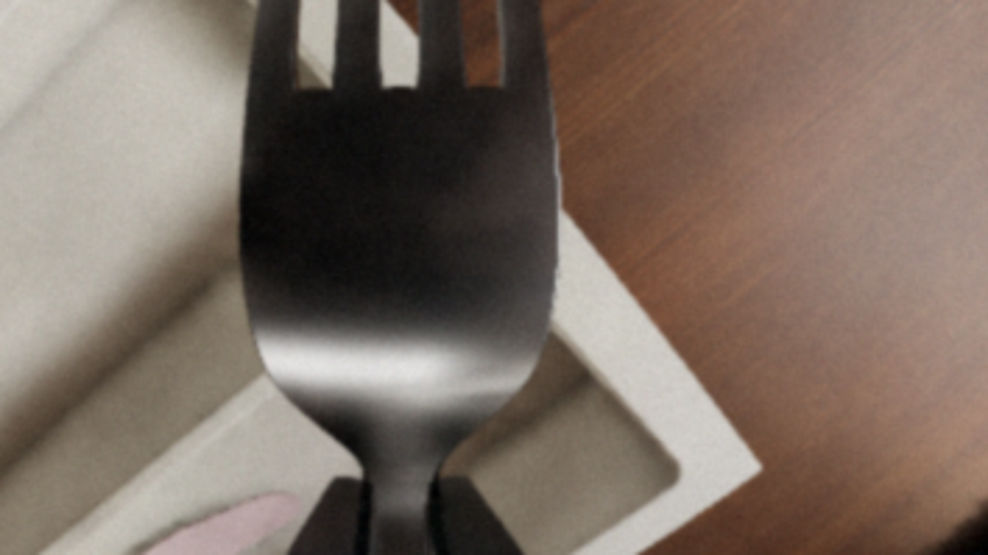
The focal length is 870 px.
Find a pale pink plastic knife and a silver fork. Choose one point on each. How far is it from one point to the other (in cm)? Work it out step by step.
Pale pink plastic knife: at (255, 520), depth ≈ 27.7 cm
Silver fork: at (367, 288), depth ≈ 7.2 cm
Offset in the image plane ≈ 9.5 cm
Depth offset = 27.7 - 7.2 = 20.5 cm
Distance = √(offset in the image plane² + depth offset²) = √(9.5² + 20.5²) = 22.6 cm
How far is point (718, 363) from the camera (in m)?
0.273
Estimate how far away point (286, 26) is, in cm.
6.9
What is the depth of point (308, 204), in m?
0.070
